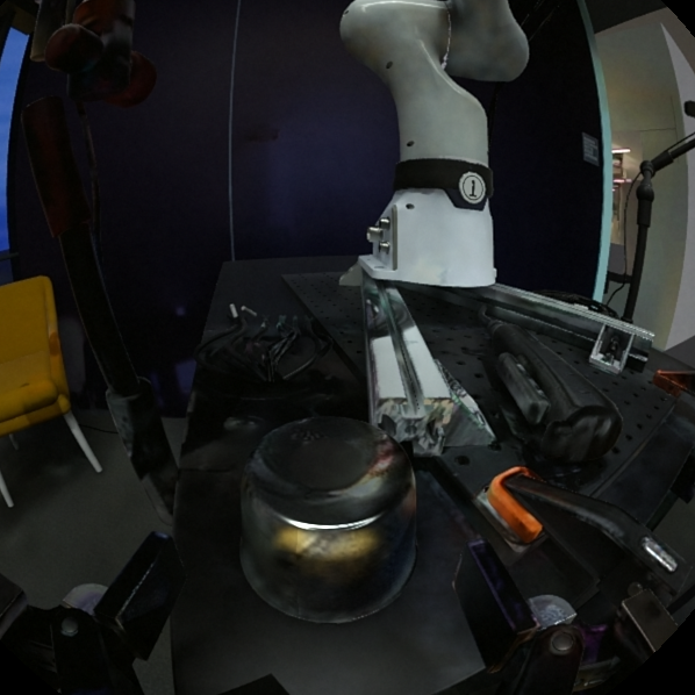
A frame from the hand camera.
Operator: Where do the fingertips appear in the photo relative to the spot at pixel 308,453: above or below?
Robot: below
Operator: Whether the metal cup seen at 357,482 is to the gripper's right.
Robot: yes
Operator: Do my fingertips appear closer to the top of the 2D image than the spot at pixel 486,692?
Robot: yes
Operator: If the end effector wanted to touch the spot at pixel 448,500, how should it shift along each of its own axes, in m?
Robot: 0.065m to the right; 0.025m down; 0.054m forward
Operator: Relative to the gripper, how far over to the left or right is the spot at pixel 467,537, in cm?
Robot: 6.8cm to the right
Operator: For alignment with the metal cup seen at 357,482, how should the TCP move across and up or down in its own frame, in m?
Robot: 0.012m to the right; 0.021m up
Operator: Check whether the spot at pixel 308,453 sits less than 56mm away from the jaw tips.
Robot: yes
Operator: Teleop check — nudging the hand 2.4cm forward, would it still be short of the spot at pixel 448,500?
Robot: yes
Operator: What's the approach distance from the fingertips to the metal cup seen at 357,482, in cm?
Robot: 0.7cm
